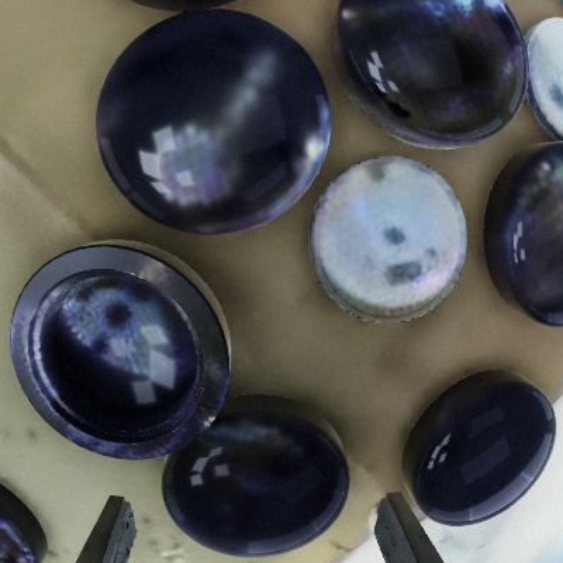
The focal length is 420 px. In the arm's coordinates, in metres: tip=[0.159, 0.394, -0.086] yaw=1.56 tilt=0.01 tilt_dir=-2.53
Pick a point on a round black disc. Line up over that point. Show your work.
Round black disc: at (266, 466)
Spot straight below the gripper: (256, 508)
Offset right in the image: about 0.003 m
Offset up in the image: about 0.015 m
Image right, in the arm's axes = (cos(yaw), sin(yaw)) = (cos(1.56), sin(1.56)) = (0.011, 1.000)
Image up, in the arm's axes = (-sin(yaw), cos(yaw)) = (-1.000, 0.011)
Move = offset right * image right + offset up * image up = 0.003 * (0.011, 1.000) + 0.015 * (-1.000, 0.011) = (-0.015, 0.003) m
New position = tip + move = (0.159, 0.394) + (-0.015, 0.003) = (0.144, 0.397) m
Distance to move = sqrt((-0.015)^2 + 0.003^2) = 0.015 m
Already lined up (within 0.02 m)? 0.015 < 0.02, so yes
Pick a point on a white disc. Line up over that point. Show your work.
White disc: at (380, 263)
Spot straight below the gripper: (256, 508)
Offset right in the image: about 0.036 m
Offset up in the image: about 0.072 m
Image right, in the arm's axes = (cos(yaw), sin(yaw)) = (cos(1.56), sin(1.56)) = (0.011, 1.000)
Image up, in the arm's axes = (-sin(yaw), cos(yaw)) = (-1.000, 0.011)
Move = offset right * image right + offset up * image up = 0.036 * (0.011, 1.000) + 0.072 * (-1.000, 0.011) = (-0.072, 0.037) m
New position = tip + move = (0.159, 0.394) + (-0.072, 0.037) = (0.087, 0.431) m
Distance to move = sqrt((-0.072)^2 + 0.037^2) = 0.081 m
Already lined up (within 0.02 m)? 0.081 >= 0.02, so no
